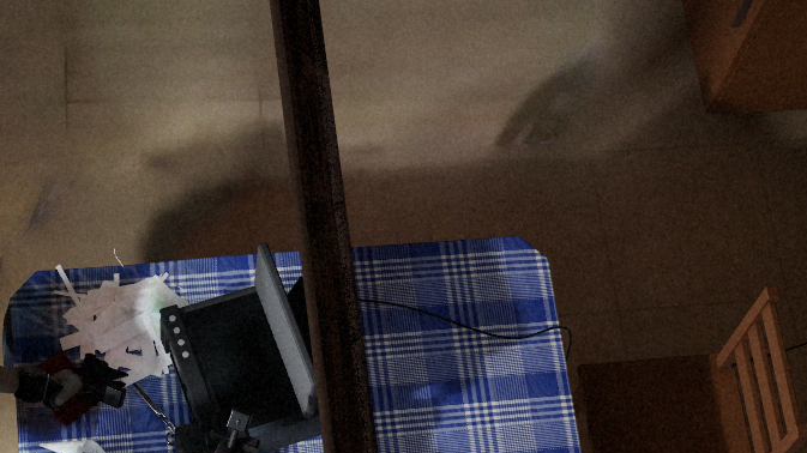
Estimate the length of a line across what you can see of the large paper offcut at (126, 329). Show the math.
Real span: about 13.5 cm
Edge pixels: (96, 346), (149, 318)
Span in the image = sqrt((149 - 96)^2 + (346 - 318)^2) = 60 px
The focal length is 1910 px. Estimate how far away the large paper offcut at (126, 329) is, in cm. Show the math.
Depth = focal length * real span / span in the image = 1910 * 13.5 / 60 = 429.8 cm
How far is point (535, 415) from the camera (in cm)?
440.1
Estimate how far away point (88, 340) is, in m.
4.308
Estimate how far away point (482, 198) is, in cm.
542.6
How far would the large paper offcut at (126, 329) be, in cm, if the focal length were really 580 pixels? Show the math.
Depth = focal length * real span / span in the image = 580 * 13.5 / 60 = 130.5 cm
